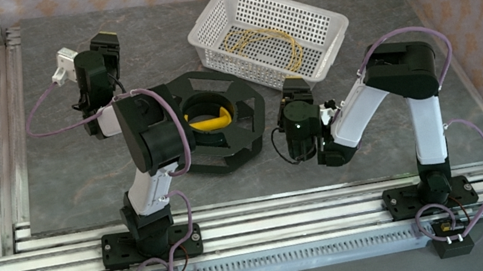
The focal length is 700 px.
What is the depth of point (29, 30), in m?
1.878
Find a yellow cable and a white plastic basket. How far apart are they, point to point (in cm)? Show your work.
Yellow cable: at (289, 36), depth ≈ 182.1 cm
White plastic basket: at (231, 11), depth ≈ 190.2 cm
Difference in the image plane ≈ 16.6 cm
Depth difference = 190.2 − 182.1 = 8.1 cm
Total distance = √(difference in the image plane² + depth difference²) = √(16.6² + 8.1²) = 18.5 cm
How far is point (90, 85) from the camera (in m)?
1.311
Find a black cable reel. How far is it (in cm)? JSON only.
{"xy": [228, 104], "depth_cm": 162.3}
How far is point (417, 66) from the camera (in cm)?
122.9
